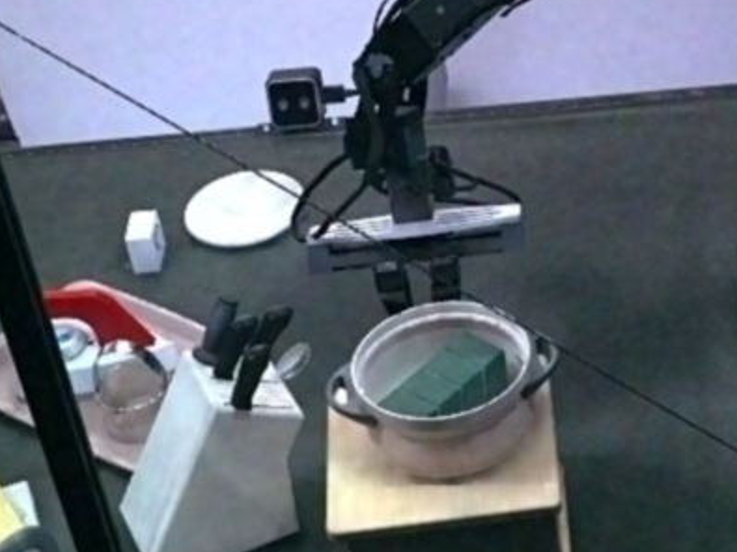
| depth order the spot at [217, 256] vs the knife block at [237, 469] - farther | the spot at [217, 256] |
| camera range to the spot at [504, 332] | 5.2 feet |
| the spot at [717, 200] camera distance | 6.3 feet |
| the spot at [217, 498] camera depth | 5.4 feet |
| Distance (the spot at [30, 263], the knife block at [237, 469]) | 1.4 feet |
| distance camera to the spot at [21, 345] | 4.1 feet |
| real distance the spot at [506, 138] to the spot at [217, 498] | 1.7 feet |
